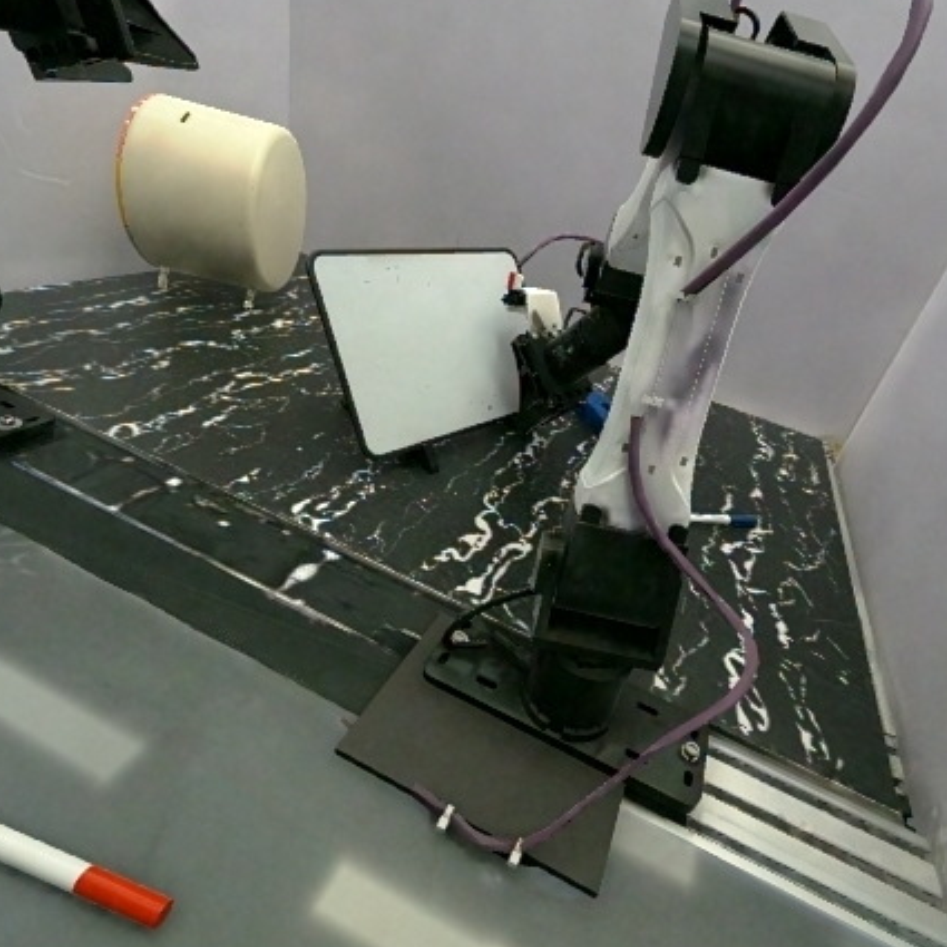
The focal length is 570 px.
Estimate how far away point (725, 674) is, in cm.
47.5
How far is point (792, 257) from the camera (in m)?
0.932
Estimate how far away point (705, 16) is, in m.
0.290
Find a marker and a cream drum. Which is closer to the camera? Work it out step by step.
Marker: at (145, 901), depth ≈ 25.7 cm
Cream drum: at (194, 219), depth ≈ 76.7 cm
Comparison: 25.7 < 76.7
Closer to the camera: marker
